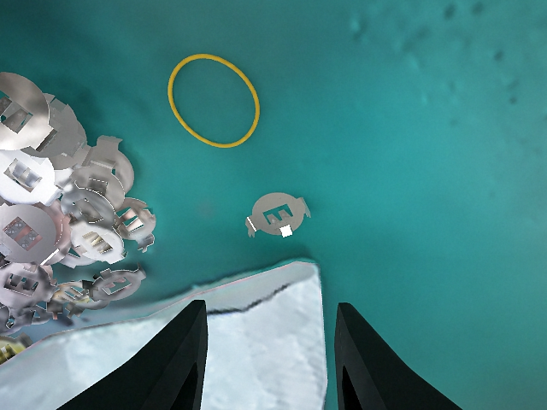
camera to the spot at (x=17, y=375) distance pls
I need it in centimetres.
13.8 cm, roughly.

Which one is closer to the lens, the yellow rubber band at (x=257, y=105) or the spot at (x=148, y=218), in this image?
Going with the yellow rubber band at (x=257, y=105).

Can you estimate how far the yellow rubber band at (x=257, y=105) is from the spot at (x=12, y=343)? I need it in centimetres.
It comes to 15.0 cm.

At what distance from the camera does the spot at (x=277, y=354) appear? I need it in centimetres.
The depth is 14.9 cm.

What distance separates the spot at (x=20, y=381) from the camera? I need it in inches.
That's 5.4 in.

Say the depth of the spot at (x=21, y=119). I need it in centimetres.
Roughly 10.8 cm.

